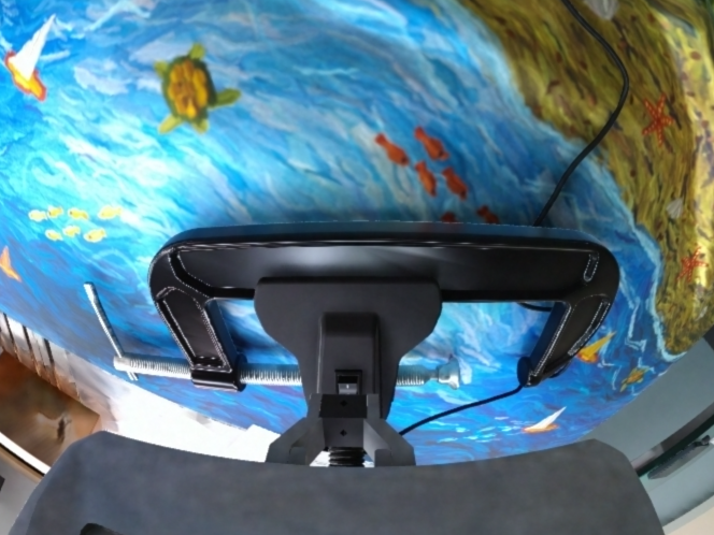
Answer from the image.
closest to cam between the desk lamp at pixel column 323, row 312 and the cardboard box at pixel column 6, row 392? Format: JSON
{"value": "desk lamp"}
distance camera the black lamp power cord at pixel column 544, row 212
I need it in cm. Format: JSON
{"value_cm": 17.0}
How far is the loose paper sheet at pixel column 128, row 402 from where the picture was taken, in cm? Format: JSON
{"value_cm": 30.6}
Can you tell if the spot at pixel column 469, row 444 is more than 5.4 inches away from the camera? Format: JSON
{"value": true}
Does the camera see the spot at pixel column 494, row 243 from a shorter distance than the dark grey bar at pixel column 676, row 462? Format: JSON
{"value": true}
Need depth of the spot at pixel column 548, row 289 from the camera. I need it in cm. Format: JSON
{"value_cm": 17.2}
